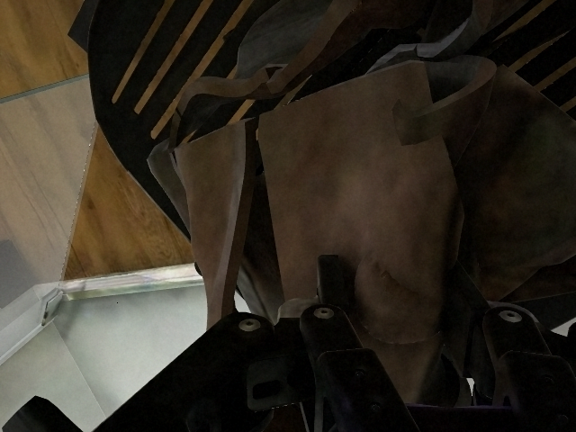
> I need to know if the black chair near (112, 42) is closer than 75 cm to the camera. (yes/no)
yes
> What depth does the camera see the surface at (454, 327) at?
14.5 cm
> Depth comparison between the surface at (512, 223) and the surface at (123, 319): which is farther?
the surface at (123, 319)
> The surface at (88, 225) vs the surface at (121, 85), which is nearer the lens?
the surface at (121, 85)
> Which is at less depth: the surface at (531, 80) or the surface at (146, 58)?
the surface at (531, 80)
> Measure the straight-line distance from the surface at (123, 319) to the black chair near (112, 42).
103.6 cm
